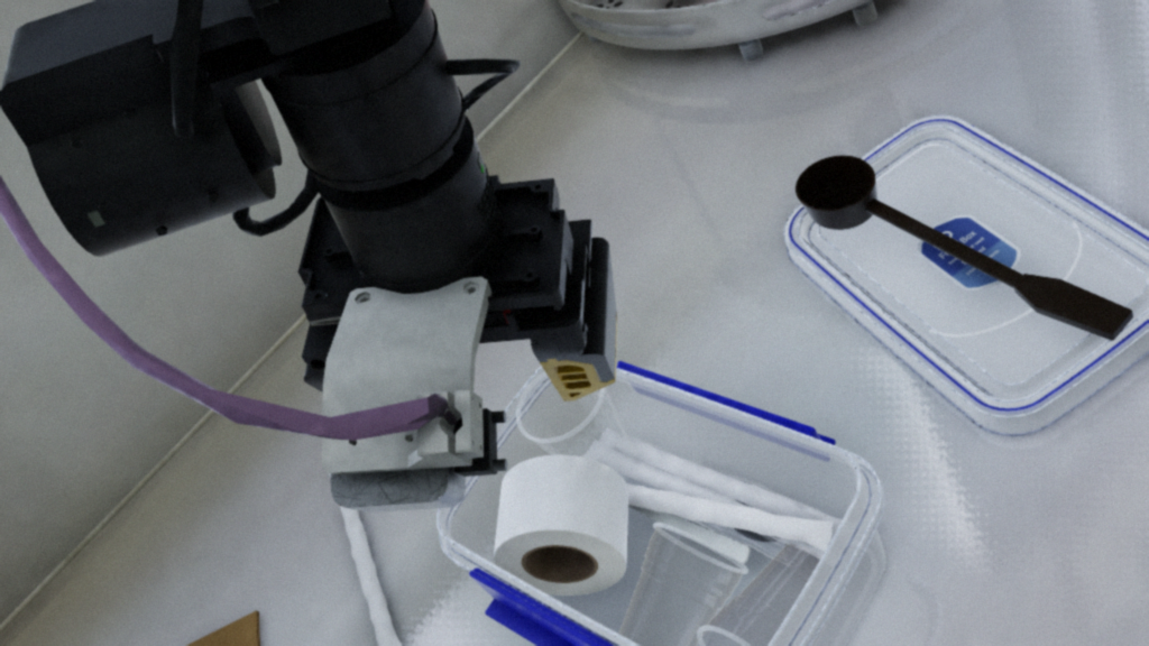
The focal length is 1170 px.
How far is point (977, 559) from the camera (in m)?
0.507
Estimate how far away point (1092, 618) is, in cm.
47.1
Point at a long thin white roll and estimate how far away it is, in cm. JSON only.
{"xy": [659, 498], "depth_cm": 57.7}
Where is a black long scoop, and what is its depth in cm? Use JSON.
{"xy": [844, 181], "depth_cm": 65.3}
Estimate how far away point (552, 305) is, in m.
0.429
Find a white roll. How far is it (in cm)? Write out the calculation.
Pixel: (566, 545)
Edge pixels: (497, 523), (627, 527)
Apparent size = √((627 − 497)² + (527 − 523)²) = 130 px
Physical size ≈ 6.2 cm
Distance = focal length × physical size ÷ apparent size = 1170 × 6.2 ÷ 130 = 55.8 cm
